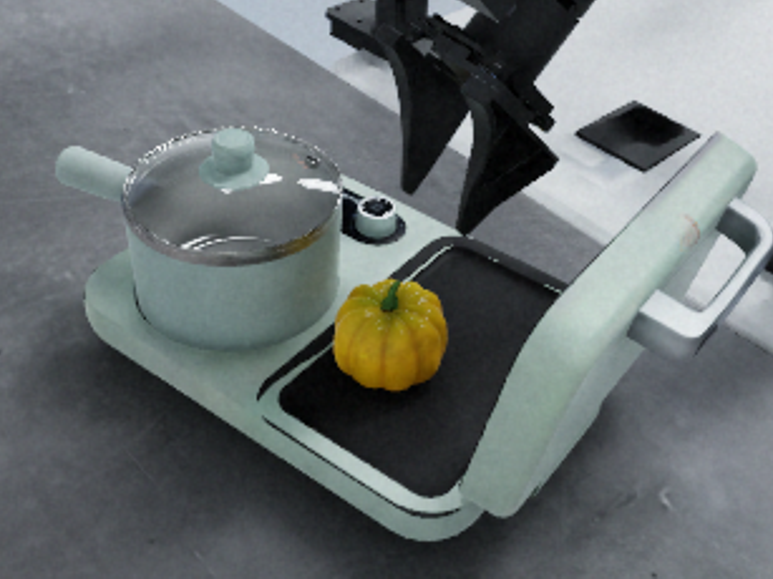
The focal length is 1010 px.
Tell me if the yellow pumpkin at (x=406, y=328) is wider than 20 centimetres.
no
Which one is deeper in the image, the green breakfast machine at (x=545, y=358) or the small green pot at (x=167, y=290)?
the small green pot
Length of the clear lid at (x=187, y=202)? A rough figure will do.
16 centimetres
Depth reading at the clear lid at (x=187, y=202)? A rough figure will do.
70 centimetres
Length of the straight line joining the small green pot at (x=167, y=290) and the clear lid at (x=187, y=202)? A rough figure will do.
6 centimetres
